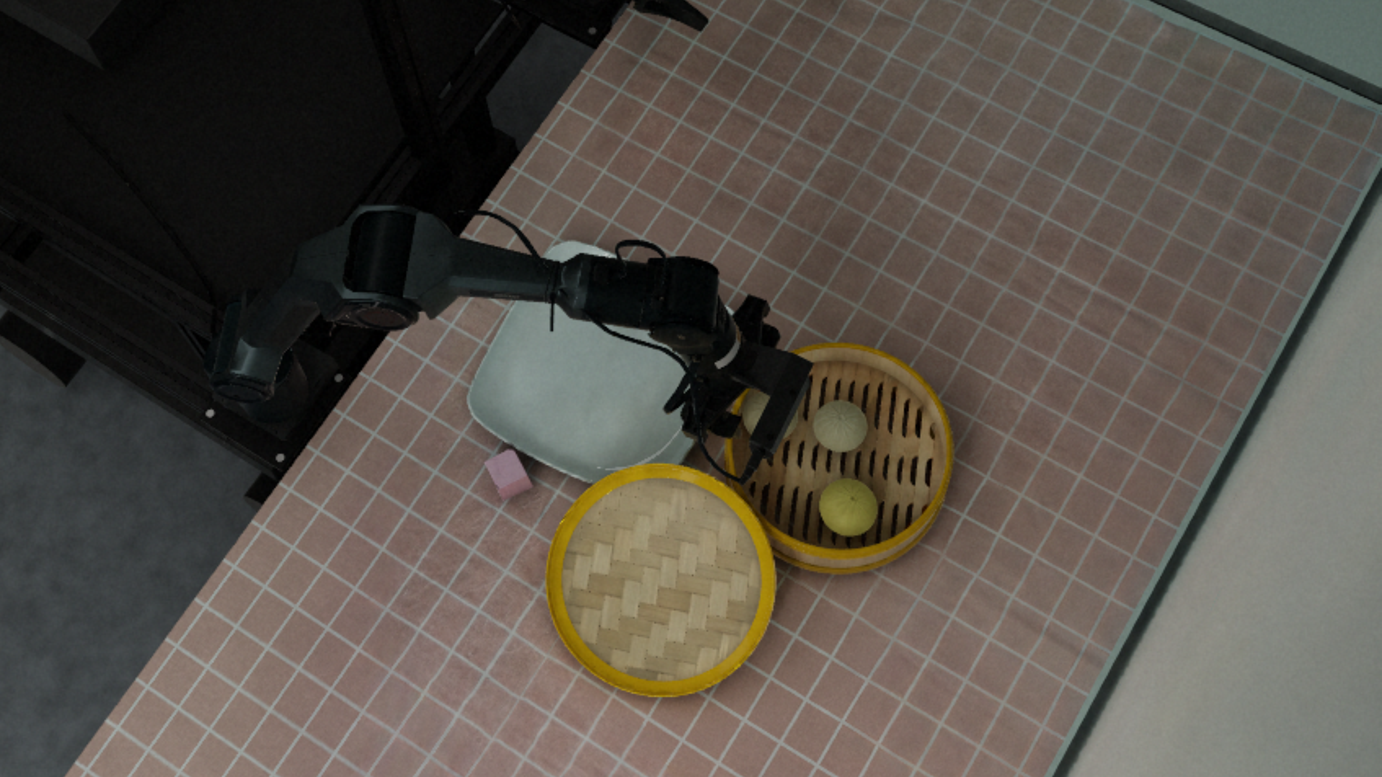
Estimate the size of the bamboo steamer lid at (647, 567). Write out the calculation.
Actual size ≈ 22.2 cm
Opposite edges: (578, 497), (742, 662)
Size in the image = √((742 − 578)² + (662 − 497)²) = 233 px
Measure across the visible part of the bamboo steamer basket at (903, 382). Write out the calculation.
Actual size ≈ 22.9 cm
Opposite edges: (795, 566), (901, 360)
Size in the image = √((901 − 795)² + (566 − 360)²) = 232 px
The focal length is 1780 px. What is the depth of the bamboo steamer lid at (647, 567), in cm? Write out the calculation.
Distance = focal length × actual size ÷ size in the image = 1780 × 22.2 ÷ 233 = 169.6 cm
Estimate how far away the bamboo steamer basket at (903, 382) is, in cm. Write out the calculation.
Distance = focal length × actual size ÷ size in the image = 1780 × 22.9 ÷ 232 = 175.7 cm
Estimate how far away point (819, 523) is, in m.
1.768
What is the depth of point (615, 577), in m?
1.741
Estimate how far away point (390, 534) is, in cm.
180.5
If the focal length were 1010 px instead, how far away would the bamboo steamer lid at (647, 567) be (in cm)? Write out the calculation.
Distance = focal length × actual size ÷ size in the image = 1010 × 22.2 ÷ 233 = 96.2 cm
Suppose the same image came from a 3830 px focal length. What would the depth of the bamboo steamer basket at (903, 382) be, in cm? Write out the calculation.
Distance = focal length × actual size ÷ size in the image = 3830 × 22.9 ÷ 232 = 378.0 cm
